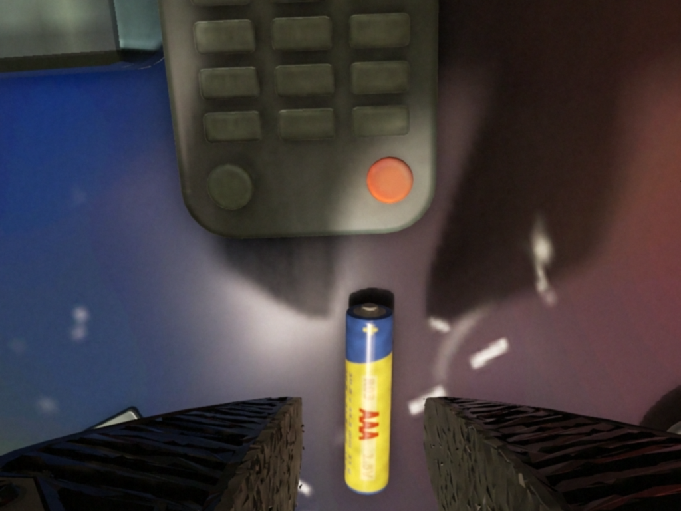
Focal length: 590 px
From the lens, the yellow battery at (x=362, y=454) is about 13.2 centimeters away.
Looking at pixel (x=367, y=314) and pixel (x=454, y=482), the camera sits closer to pixel (x=454, y=482).
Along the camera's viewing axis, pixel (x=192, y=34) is 10.1 centimeters out.
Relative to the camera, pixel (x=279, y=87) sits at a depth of 10.2 centimeters.
